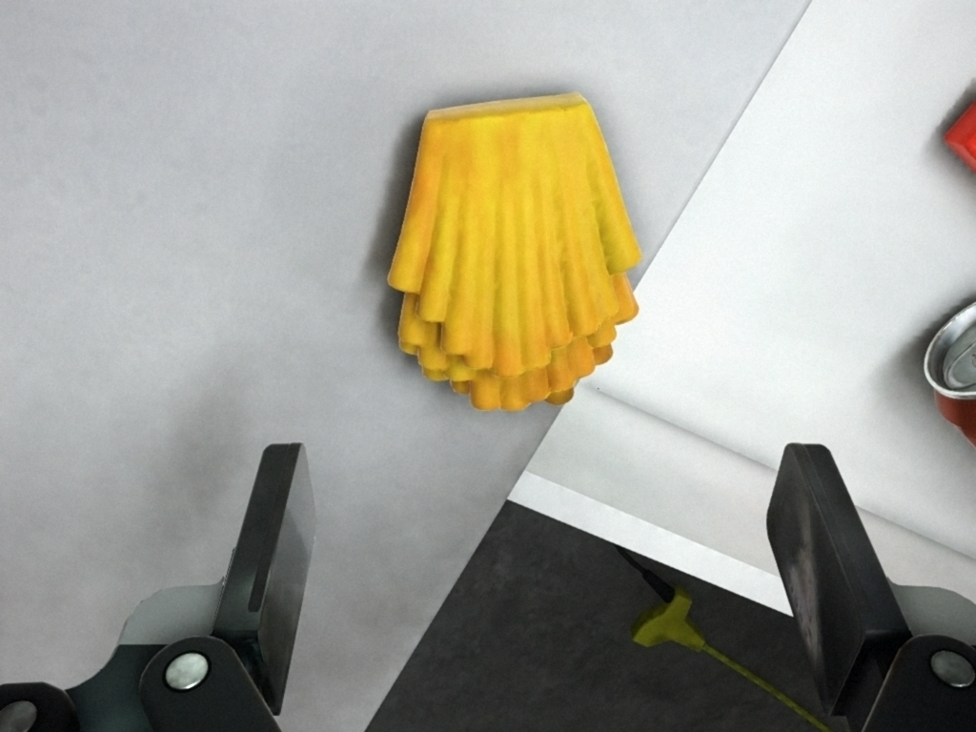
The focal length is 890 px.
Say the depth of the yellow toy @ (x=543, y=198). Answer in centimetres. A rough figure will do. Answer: Approx. 17 centimetres
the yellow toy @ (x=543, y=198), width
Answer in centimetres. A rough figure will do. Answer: Approx. 5 centimetres
